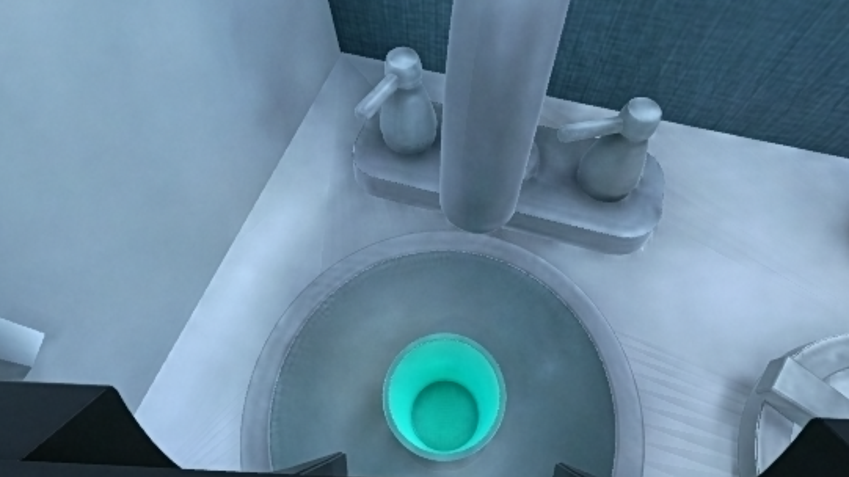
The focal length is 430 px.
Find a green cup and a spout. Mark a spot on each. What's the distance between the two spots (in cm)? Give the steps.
Green cup: pixel (440, 383), depth ≈ 23.3 cm
Spout: pixel (518, 7), depth ≈ 6.2 cm
Difference across the image ≈ 10.6 cm
Depth difference = 23.3 - 6.2 = 17.1 cm
Straight-line distance = sqrt(difference across the image^2 + depth difference^2) = sqrt(10.6^2 + 17.1^2) = 20.1 cm
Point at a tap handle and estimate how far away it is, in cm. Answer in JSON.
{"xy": [597, 176], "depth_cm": 19.0}
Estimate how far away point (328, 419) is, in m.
0.207
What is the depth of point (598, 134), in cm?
17.0
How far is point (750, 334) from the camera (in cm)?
18.9
